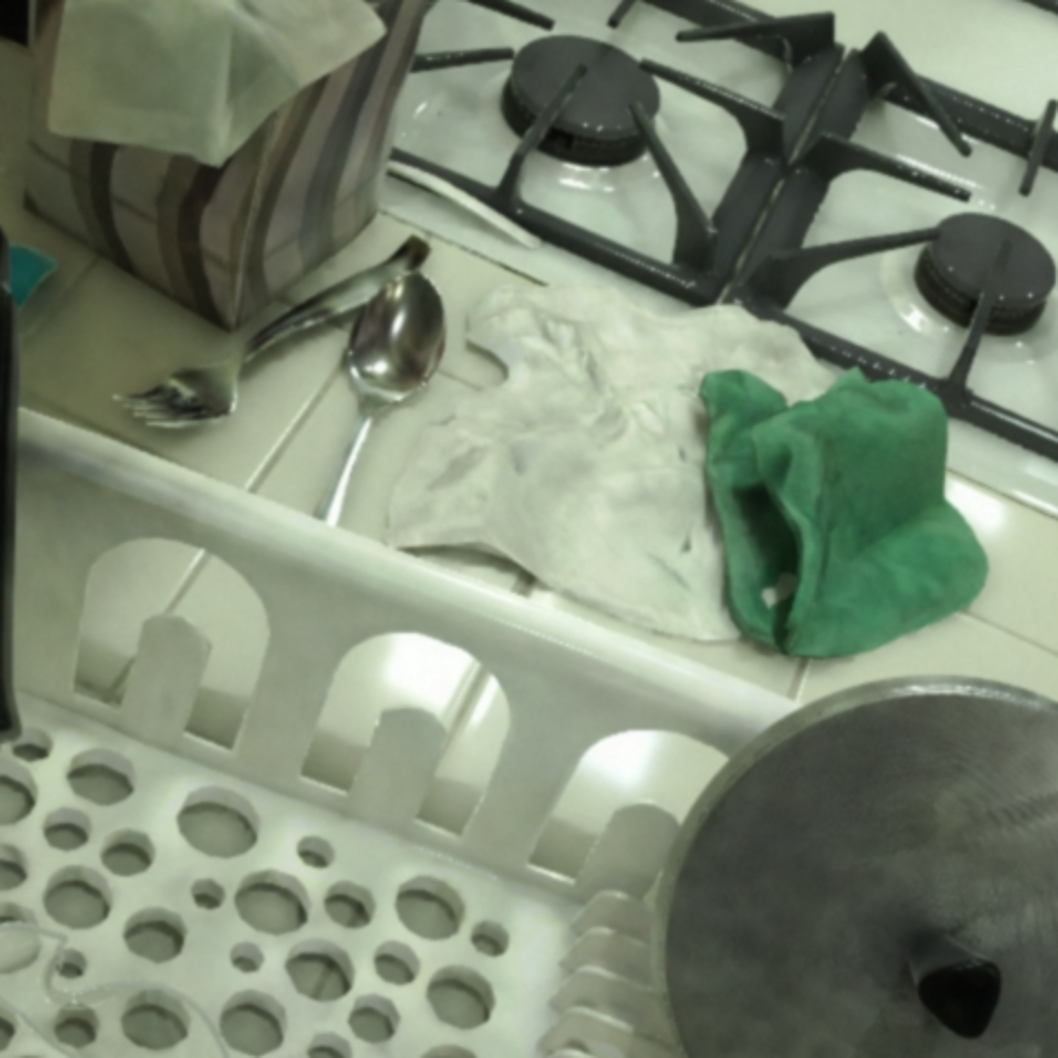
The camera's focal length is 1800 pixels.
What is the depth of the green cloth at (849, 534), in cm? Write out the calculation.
True size ≈ 11.5 cm
Endpoints: (828, 387), (867, 652)
Size in pixels = √((867 − 828)² + (652 − 387)²) = 268 px
Depth = focal length × true size ÷ size in pixels = 1800 × 11.5 ÷ 268 = 77.2 cm
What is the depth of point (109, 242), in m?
0.743
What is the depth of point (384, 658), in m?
0.657
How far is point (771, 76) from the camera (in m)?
1.002
